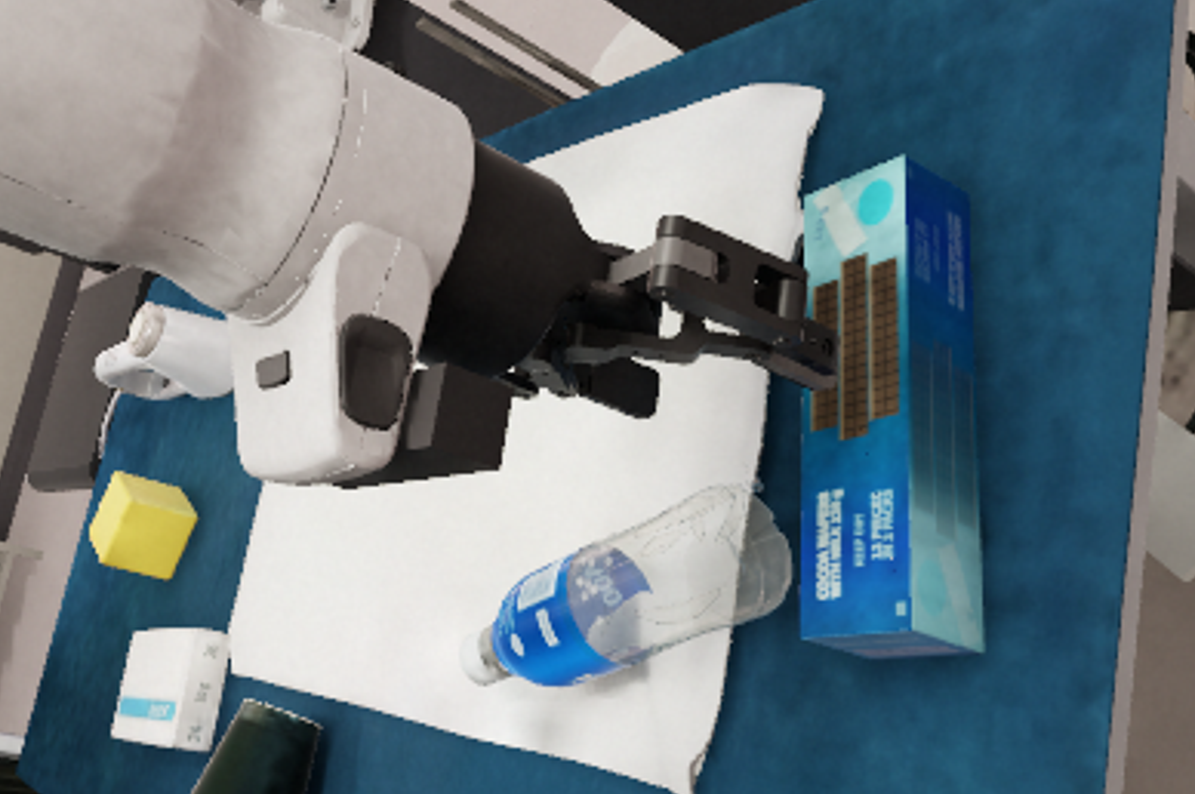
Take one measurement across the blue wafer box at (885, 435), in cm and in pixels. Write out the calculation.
Real size ≈ 21.2 cm
Opposite edges: (877, 166), (893, 658)
Size in the image = √((893 - 877)² + (658 - 166)²) = 492 px
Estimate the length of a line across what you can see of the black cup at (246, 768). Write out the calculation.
Real size ≈ 6.8 cm
Opposite edges: (213, 757), (307, 788)
Size in the image = √((307 - 213)² + (788 - 757)²) = 99 px
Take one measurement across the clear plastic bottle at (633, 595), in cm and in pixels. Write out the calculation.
Real size ≈ 5.9 cm
Opposite edges: (604, 538), (661, 649)
Size in the image = √((661 - 604)² + (649 - 538)²) = 125 px
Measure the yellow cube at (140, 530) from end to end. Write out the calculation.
Real size ≈ 9.4 cm
Opposite edges: (129, 572), (155, 480)
Size in the image = √((155 - 129)² + (572 - 480)²) = 96 px
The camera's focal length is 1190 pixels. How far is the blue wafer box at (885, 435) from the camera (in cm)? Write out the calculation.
Depth = focal length × real size / size in the image = 1190 × 21.2 / 492 = 51.3 cm
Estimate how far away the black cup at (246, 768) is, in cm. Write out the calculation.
Depth = focal length × real size / size in the image = 1190 × 6.8 / 99 = 81.7 cm
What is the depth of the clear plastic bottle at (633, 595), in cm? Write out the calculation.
Depth = focal length × real size / size in the image = 1190 × 5.9 / 125 = 56.2 cm
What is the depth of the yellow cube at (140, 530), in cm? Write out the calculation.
Depth = focal length × real size / size in the image = 1190 × 9.4 / 96 = 116.5 cm
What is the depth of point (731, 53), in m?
0.708
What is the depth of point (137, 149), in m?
0.301
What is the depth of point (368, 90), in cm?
33.7
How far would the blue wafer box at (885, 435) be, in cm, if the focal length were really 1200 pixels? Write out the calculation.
Depth = focal length × real size / size in the image = 1200 × 21.2 / 492 = 51.7 cm
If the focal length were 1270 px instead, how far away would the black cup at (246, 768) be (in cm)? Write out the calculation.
Depth = focal length × real size / size in the image = 1270 × 6.8 / 99 = 87.2 cm
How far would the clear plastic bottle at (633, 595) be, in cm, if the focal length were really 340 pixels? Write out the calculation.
Depth = focal length × real size / size in the image = 340 × 5.9 / 125 = 16.0 cm
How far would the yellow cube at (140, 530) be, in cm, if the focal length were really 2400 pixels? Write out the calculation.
Depth = focal length × real size / size in the image = 2400 × 9.4 / 96 = 235.0 cm
